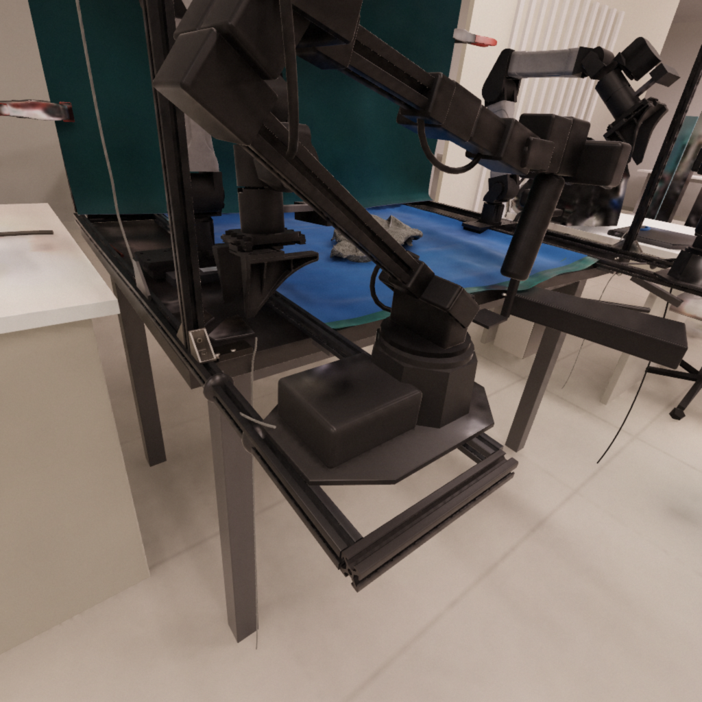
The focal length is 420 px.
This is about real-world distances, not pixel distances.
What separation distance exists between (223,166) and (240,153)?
0.70 m

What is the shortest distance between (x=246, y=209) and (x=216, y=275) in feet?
0.78

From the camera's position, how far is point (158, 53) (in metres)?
0.34

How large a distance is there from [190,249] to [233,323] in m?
0.18

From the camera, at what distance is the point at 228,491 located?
68.1 cm

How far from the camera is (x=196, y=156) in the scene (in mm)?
654

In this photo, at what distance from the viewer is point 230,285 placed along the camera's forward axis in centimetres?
59.7

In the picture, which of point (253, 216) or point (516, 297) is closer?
point (253, 216)

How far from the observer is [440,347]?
0.38 metres

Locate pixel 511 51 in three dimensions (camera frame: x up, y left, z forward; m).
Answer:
(0.792, -0.425, 1.109)

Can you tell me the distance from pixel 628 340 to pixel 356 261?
1.739 ft

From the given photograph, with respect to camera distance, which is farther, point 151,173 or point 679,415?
point 679,415

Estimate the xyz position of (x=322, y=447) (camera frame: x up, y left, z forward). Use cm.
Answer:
(-7.5, 2.2, 32.6)

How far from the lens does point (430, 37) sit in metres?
1.33

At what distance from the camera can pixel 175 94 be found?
0.20 metres

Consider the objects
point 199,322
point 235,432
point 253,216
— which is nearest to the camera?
point 199,322

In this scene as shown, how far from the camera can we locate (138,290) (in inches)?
24.37

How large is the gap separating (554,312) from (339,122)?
88.9 centimetres

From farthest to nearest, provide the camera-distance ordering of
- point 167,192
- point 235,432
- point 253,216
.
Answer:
point 235,432, point 253,216, point 167,192

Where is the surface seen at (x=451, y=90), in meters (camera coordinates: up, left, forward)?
(0.174, -0.067, 0.280)

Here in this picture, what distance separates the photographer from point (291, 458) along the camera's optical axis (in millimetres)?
338

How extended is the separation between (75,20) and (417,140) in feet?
3.35
